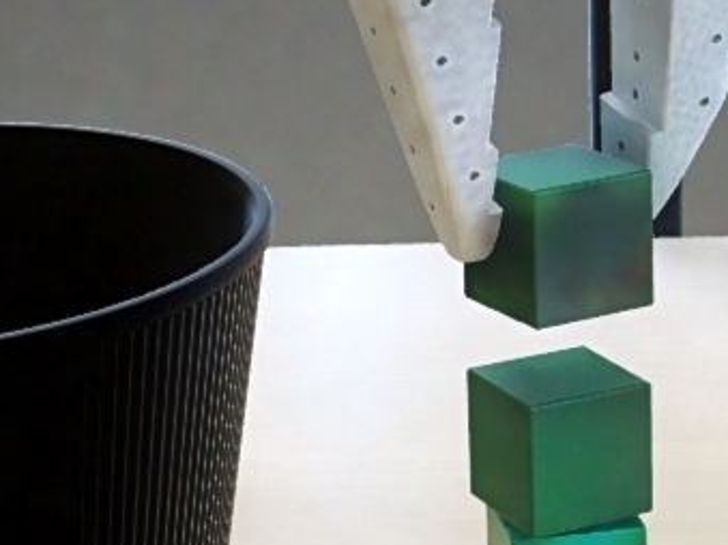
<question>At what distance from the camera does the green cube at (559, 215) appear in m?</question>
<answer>0.371 metres</answer>
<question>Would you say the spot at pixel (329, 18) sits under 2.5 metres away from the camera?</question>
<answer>yes</answer>
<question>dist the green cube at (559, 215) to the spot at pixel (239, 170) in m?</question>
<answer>0.072 metres</answer>
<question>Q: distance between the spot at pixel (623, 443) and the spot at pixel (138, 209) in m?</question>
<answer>0.104 metres</answer>
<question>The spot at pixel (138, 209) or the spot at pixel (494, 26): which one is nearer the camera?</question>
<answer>the spot at pixel (494, 26)</answer>
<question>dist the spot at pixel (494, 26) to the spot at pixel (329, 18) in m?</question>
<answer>0.936 metres</answer>
